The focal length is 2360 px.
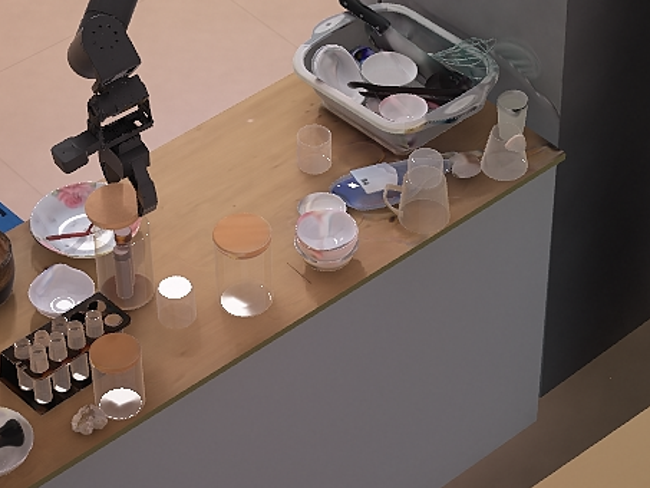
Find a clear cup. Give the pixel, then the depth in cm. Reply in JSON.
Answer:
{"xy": [178, 313], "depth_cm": 405.7}

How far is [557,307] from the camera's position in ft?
15.72

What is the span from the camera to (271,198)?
4.33 meters

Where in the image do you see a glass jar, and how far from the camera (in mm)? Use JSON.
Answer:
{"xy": [246, 274], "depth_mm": 4025}

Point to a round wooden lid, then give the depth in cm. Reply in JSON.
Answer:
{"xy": [118, 204], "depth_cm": 399.1}

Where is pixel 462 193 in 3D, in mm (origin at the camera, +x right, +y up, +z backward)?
(253, 94, -4333)

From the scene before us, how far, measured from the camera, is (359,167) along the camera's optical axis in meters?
4.39

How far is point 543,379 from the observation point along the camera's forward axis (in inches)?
193.09

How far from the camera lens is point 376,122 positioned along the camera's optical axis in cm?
431.4

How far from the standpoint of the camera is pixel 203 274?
4.18 metres

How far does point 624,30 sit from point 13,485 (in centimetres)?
146.2

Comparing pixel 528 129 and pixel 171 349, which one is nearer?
pixel 171 349

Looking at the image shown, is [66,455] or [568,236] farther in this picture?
[568,236]

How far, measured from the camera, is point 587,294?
15.922 ft

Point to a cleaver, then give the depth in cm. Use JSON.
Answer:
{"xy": [375, 19], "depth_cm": 450.8}

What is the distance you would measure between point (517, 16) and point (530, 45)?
0.194 feet

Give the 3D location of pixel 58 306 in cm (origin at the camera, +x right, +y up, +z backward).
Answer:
(-46.6, -10.9, -411.7)

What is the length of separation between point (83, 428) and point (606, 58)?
4.123 ft

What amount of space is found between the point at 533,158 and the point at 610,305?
65.0cm

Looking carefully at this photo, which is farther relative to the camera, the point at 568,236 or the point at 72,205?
the point at 568,236

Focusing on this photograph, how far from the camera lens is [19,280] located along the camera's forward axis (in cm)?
417.4
